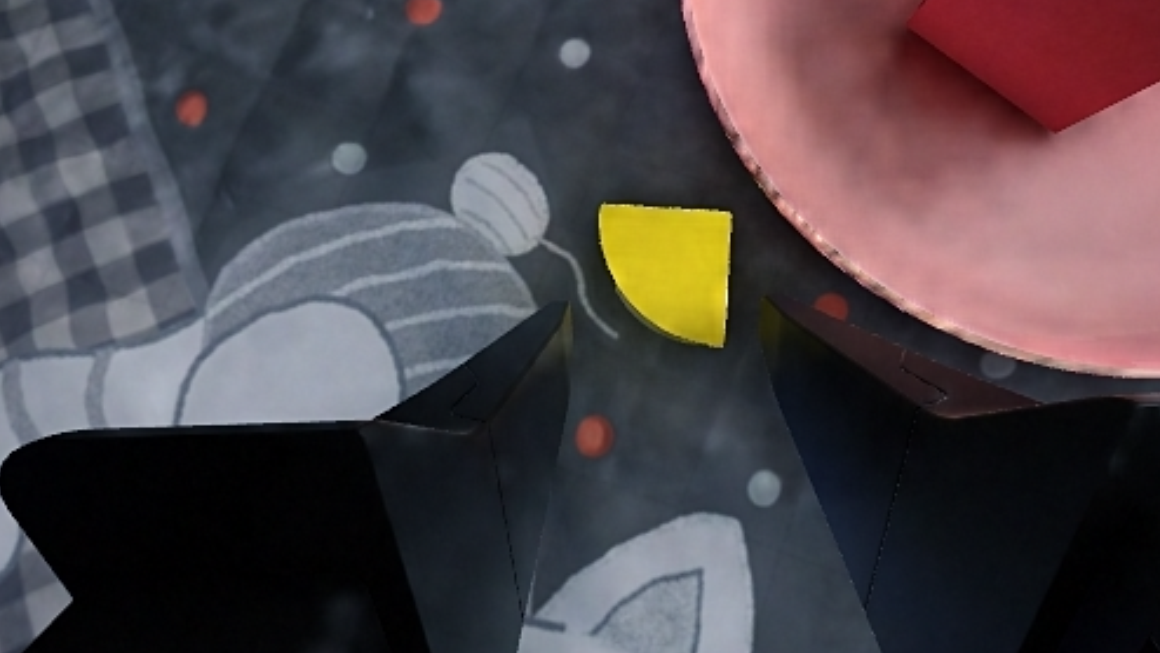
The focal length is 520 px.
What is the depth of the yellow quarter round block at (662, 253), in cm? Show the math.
Real size ~ 2.7 cm
Opposite edges: (659, 333), (665, 206)
Size in pixels = sqrt((665 - 659)**2 + (333 - 206)**2) = 127 px
Distance = focal length * real size / size in pixels = 520 * 2.7 / 127 = 11.1 cm
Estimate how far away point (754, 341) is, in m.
0.14
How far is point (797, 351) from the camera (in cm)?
9.1
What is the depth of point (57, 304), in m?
0.14
